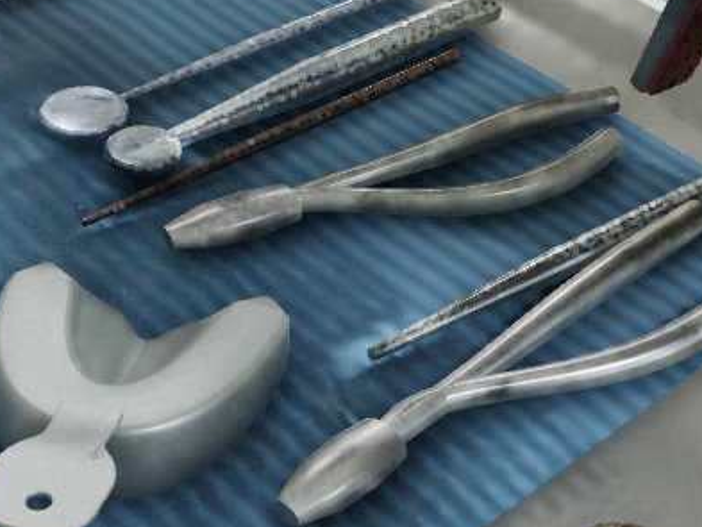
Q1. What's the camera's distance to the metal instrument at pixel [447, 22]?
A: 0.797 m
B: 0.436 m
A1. B

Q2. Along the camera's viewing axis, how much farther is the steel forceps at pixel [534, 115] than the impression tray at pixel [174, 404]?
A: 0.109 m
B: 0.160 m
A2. A

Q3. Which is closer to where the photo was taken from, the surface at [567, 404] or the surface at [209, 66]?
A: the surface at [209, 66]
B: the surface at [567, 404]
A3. B

